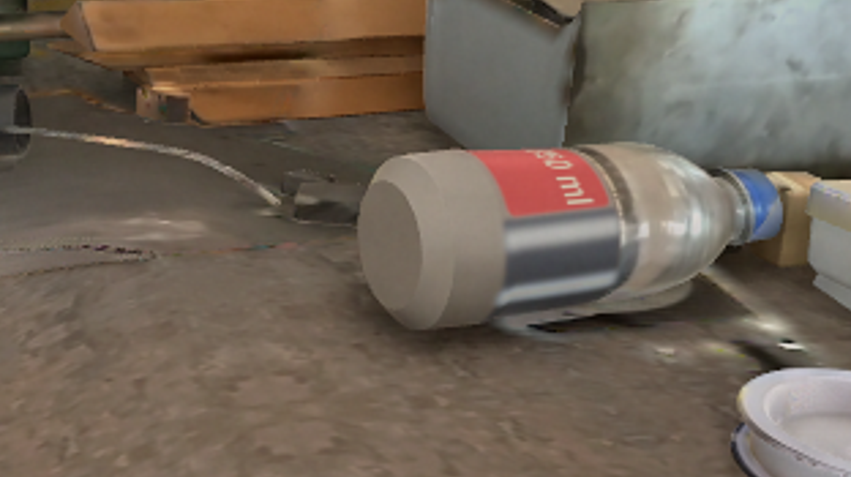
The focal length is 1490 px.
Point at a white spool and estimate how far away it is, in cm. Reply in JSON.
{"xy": [797, 423], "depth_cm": 47.4}
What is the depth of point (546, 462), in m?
0.455
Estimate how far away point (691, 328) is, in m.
0.558
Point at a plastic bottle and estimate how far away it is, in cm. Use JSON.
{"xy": [576, 205], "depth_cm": 53.7}
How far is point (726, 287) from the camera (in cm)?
59.9
